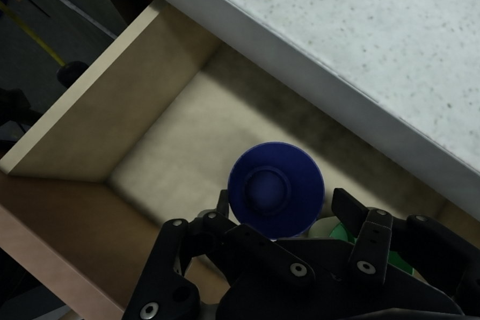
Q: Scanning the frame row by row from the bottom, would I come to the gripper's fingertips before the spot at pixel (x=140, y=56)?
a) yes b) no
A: a
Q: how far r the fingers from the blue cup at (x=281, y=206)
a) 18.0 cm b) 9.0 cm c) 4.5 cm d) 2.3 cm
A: c
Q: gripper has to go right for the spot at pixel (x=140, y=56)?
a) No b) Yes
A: a
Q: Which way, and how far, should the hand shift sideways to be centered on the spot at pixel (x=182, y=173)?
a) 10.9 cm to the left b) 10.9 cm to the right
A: a
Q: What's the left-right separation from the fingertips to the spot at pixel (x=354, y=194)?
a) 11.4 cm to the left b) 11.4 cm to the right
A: b
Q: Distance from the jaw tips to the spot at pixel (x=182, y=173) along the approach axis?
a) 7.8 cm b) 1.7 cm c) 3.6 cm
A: a
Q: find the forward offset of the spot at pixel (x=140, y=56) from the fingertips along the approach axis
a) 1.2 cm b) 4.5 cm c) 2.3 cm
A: b
